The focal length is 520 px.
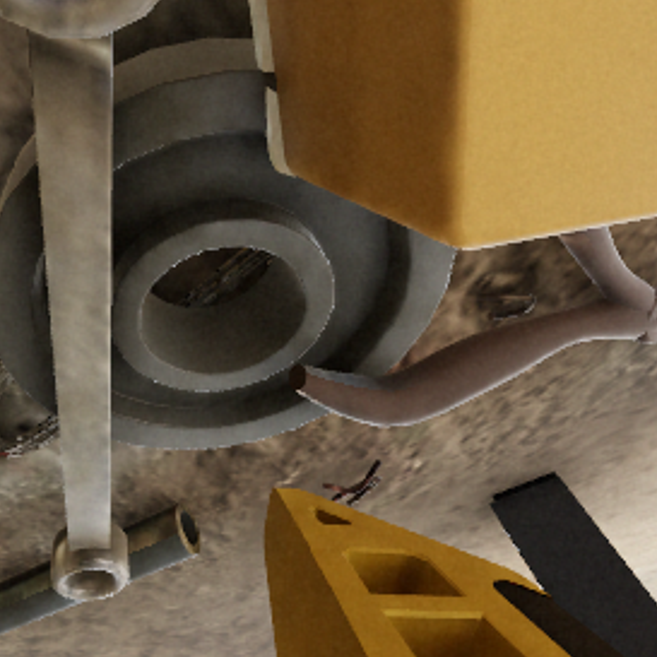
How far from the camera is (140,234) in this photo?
0.12 meters

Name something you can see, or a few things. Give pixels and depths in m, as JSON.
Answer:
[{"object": "spanner", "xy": [68, 3], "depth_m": 0.066}]

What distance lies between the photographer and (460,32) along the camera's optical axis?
0.208 feet

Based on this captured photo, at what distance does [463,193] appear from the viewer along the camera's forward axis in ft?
0.24

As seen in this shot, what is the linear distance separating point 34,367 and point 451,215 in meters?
0.11

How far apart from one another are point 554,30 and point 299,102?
0.04m

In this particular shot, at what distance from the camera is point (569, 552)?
36.0 centimetres

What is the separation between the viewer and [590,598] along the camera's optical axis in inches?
13.66

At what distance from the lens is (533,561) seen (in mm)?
362

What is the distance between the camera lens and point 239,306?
169 mm

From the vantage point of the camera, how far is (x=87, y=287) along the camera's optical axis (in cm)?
10.4

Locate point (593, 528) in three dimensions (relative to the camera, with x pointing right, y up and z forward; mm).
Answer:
(124, -104, 364)

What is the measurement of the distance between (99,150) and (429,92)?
0.185 ft

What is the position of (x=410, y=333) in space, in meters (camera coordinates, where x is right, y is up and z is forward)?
(0.016, 0.001, 0.168)
